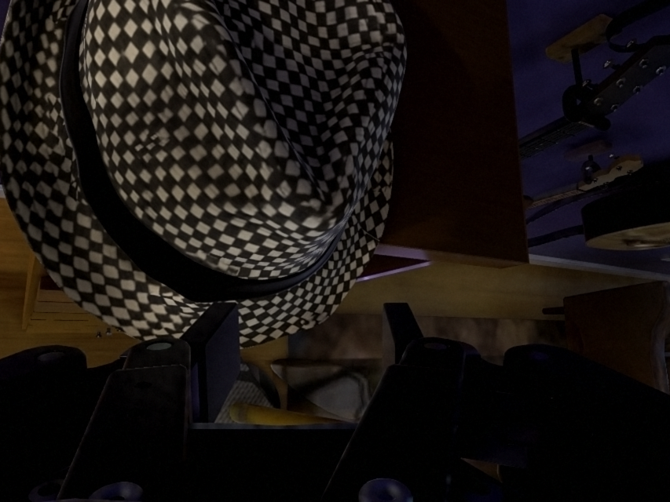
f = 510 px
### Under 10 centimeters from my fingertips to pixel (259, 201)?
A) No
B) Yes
B

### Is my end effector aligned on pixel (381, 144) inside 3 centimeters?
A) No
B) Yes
A

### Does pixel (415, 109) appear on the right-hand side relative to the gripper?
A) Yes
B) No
A

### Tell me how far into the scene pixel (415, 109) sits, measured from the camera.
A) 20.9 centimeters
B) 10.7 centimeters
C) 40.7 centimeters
C

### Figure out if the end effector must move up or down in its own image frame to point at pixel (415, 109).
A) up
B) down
A

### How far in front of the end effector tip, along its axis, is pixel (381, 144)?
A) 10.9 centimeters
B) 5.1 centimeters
A

